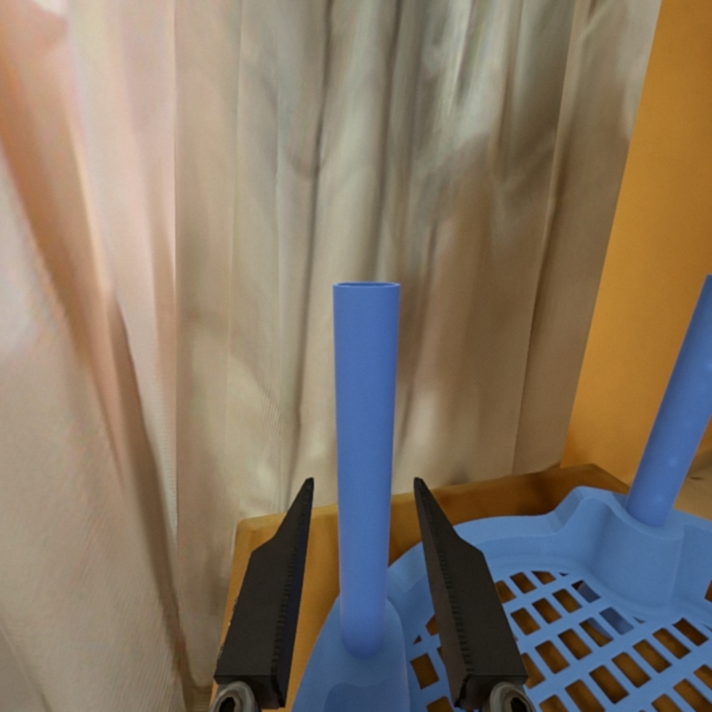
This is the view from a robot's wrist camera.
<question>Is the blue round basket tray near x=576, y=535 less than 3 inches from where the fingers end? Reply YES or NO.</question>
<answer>NO</answer>
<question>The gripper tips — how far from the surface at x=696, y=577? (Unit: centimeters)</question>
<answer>26.2 centimeters</answer>
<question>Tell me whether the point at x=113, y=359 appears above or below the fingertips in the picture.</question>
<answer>above</answer>
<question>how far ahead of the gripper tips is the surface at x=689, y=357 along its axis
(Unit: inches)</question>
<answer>2.6 inches</answer>
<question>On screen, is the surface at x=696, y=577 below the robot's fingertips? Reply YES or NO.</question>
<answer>YES</answer>
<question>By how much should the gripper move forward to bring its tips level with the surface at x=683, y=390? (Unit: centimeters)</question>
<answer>5.9 centimeters</answer>
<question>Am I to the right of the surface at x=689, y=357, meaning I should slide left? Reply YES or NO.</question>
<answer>NO</answer>
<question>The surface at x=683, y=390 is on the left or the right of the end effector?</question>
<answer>right</answer>
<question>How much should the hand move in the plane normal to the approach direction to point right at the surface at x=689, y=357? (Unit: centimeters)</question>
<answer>right 19.0 centimeters, then up 2.5 centimeters</answer>
